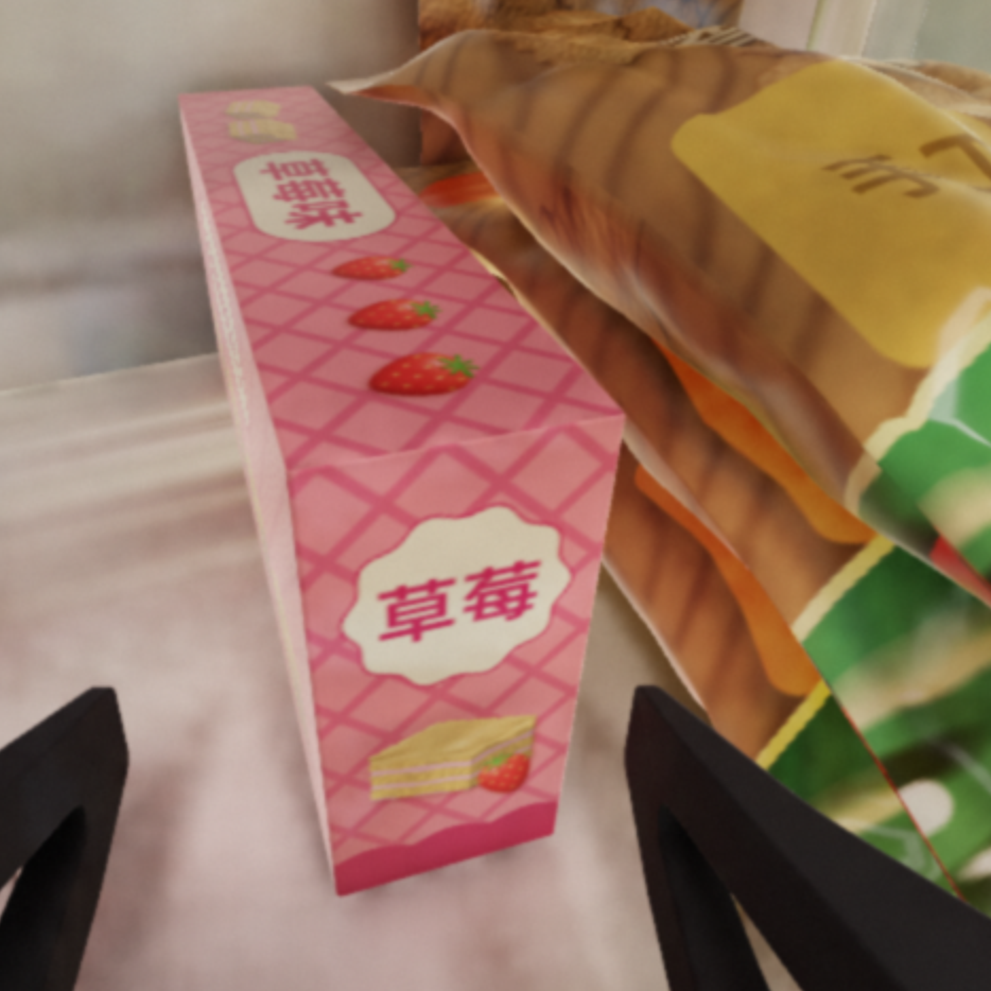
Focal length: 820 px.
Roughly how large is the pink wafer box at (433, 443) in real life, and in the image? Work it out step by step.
Real span: about 13.9 cm
Edge pixels: (370, 149), (521, 844)
Apparent span = sqrt((521 - 370)^2 + (844 - 149)^2) = 711 px
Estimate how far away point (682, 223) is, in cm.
11.3
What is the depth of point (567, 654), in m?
0.12
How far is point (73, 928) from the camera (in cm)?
9.5
